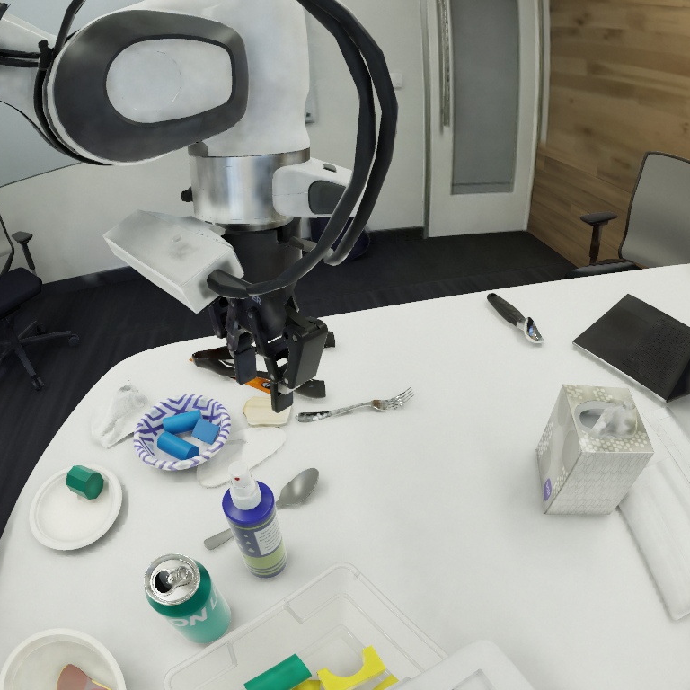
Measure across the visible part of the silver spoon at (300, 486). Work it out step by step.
True span ~ 6.8 cm
Endpoints: (279, 505), (318, 471)
Span in the image = sqrt((318 - 279)**2 + (505 - 471)**2) = 52 px
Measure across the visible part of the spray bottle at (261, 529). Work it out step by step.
True span ~ 4.8 cm
Endpoints: (233, 537), (280, 524)
Span in the image = sqrt((280 - 233)**2 + (537 - 524)**2) = 49 px
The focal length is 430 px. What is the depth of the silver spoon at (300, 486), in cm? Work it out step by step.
Depth = focal length * true span / span in the image = 430 * 6.8 / 52 = 56.2 cm
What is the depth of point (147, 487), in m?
0.57
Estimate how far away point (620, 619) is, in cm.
32.4
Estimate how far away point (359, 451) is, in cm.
59.8
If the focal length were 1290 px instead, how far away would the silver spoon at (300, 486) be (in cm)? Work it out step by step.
Depth = focal length * true span / span in the image = 1290 * 6.8 / 52 = 168.7 cm
